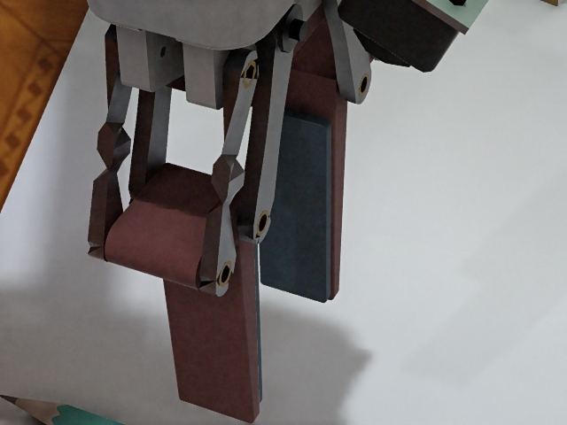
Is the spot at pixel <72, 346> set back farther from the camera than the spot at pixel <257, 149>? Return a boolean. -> true
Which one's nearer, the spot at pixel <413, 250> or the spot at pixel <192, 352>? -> The spot at pixel <192, 352> is closer.
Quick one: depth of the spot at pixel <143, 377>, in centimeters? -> 52.6 cm or so.
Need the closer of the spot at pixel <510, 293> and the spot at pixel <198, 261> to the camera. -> The spot at pixel <198, 261> is in front.
